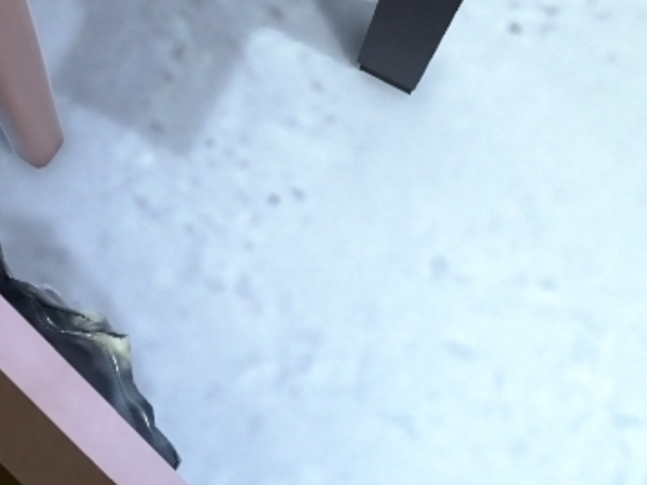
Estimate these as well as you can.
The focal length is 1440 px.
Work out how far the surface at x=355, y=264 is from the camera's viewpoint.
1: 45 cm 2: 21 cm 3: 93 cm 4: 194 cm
3

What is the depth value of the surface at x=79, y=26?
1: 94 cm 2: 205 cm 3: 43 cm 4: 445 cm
1

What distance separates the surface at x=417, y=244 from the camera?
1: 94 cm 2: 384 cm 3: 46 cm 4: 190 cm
1

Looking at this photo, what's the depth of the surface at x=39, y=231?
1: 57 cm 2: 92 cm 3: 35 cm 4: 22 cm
2

